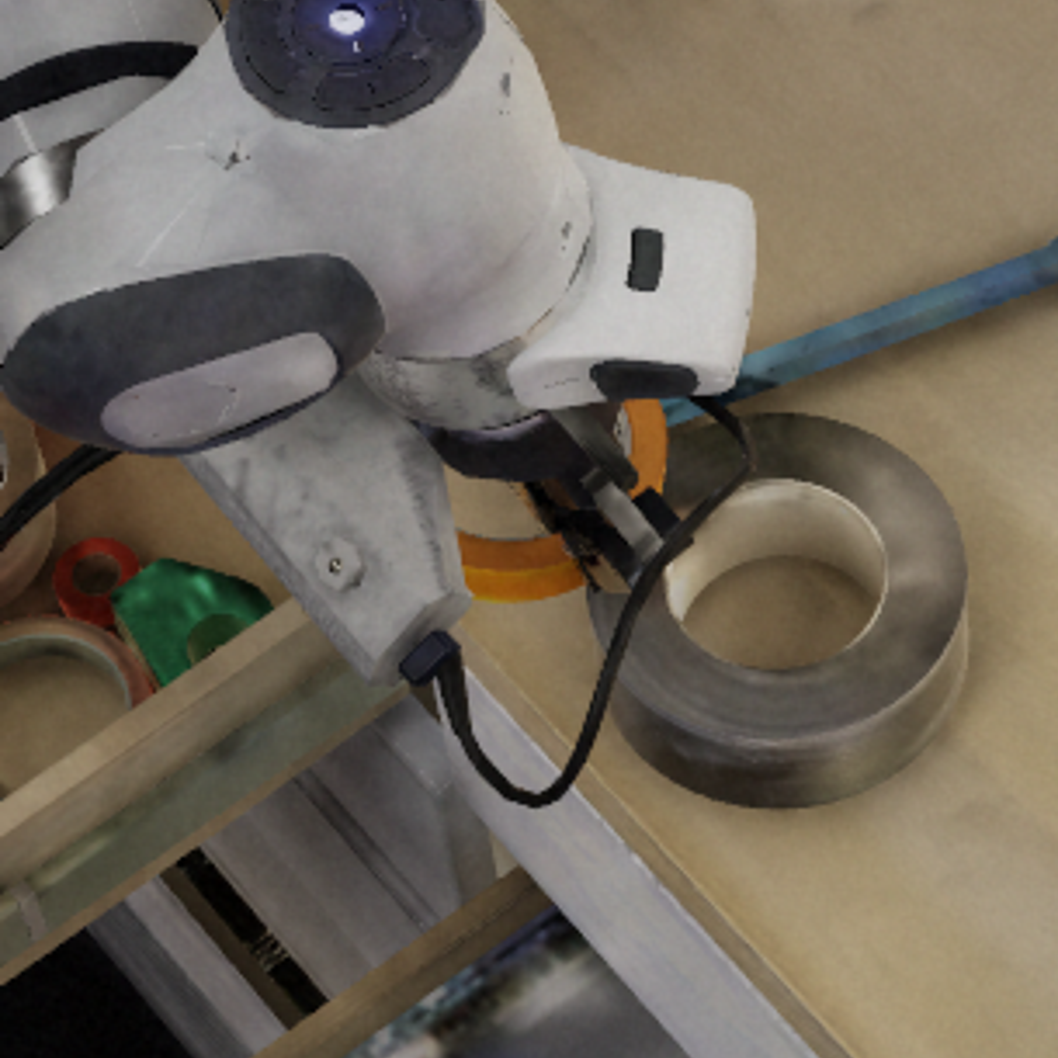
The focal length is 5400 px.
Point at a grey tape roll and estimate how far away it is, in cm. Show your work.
Pixel: (671, 688)
Edges: (723, 800), (902, 455)
Span in pixels = sqrt((902 - 723)**2 + (800 - 455)**2) = 389 px
Real span ~ 13.6 cm
Distance from the camera = focal length * real span / span in pixels = 5400 * 13.6 / 389 = 188.8 cm
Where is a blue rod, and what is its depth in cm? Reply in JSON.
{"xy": [806, 352], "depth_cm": 194.4}
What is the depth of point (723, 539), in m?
1.902
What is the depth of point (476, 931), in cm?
208.9
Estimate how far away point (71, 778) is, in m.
1.966
